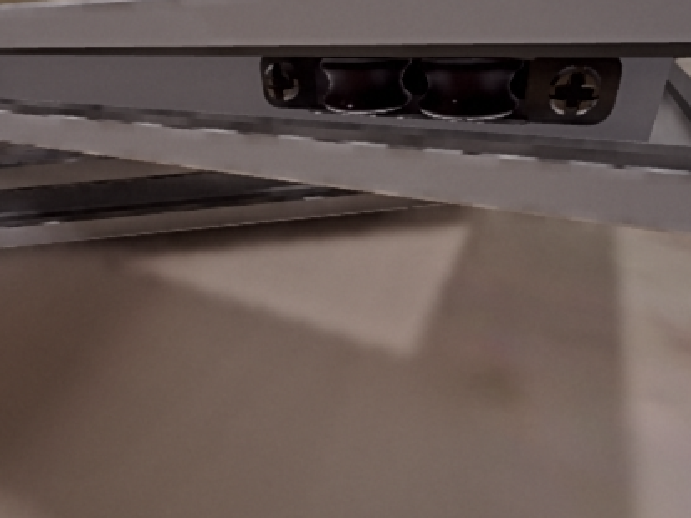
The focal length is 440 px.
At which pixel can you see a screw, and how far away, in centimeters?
(578,84), 6.2 centimeters

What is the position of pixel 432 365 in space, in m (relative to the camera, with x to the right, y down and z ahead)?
(0.021, 0.025, 0.108)

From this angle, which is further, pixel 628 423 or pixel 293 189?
pixel 293 189

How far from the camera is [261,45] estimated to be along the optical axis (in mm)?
69

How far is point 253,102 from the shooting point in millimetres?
89

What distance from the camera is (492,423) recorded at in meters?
0.095

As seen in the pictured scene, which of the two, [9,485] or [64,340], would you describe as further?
[64,340]

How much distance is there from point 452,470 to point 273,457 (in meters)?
0.035

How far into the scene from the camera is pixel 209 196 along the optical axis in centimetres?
16.8

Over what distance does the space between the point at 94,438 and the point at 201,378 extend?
2.4 centimetres

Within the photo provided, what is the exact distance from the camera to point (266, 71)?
3.14 inches

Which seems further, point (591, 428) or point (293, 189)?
point (293, 189)

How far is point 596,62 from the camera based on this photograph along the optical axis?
61 mm

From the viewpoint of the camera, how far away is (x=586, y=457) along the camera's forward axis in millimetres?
88

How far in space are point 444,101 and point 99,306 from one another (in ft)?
0.377

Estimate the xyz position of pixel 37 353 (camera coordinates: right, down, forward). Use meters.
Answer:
(-0.081, 0.024, 0.116)

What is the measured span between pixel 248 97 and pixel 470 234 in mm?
96

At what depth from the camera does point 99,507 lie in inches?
3.27
